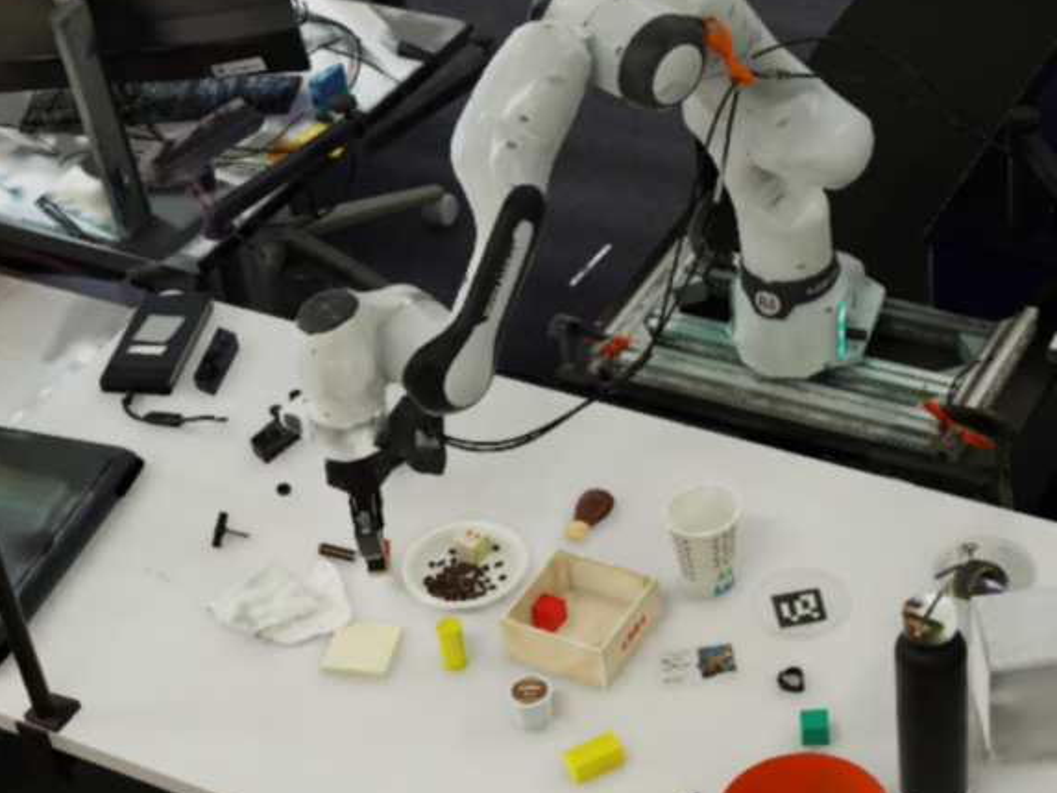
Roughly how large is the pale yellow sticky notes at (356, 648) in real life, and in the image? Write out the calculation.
Real size ~ 8.1 cm
Opposite edges: (329, 646), (397, 652)
Apparent size = sqrt((397 - 329)**2 + (652 - 646)**2) = 68 px
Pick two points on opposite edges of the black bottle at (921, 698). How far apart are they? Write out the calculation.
Real size ~ 7.0 cm
Opposite edges: (896, 699), (967, 698)
Apparent size = sqrt((967 - 896)**2 + (699 - 698)**2) = 71 px
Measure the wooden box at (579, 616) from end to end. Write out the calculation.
Real size ~ 15.4 cm
Opposite edges: (517, 597), (646, 638)
Apparent size = sqrt((646 - 517)**2 + (638 - 597)**2) = 135 px
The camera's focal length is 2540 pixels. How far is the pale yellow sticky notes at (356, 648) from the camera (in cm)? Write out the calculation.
Distance = focal length * real size / apparent size = 2540 * 8.1 / 68 = 302.6 cm
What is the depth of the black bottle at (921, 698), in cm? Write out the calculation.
Distance = focal length * real size / apparent size = 2540 * 7.0 / 71 = 250.4 cm
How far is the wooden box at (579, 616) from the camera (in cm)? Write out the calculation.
Distance = focal length * real size / apparent size = 2540 * 15.4 / 135 = 289.7 cm
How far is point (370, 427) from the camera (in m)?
2.768
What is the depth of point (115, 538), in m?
3.145
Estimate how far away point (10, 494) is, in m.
3.190
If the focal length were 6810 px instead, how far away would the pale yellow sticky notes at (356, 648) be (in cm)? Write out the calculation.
Distance = focal length * real size / apparent size = 6810 * 8.1 / 68 = 811.2 cm
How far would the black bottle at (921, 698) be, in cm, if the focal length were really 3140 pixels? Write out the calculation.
Distance = focal length * real size / apparent size = 3140 * 7.0 / 71 = 309.6 cm
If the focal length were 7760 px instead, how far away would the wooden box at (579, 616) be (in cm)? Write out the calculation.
Distance = focal length * real size / apparent size = 7760 * 15.4 / 135 = 885.2 cm
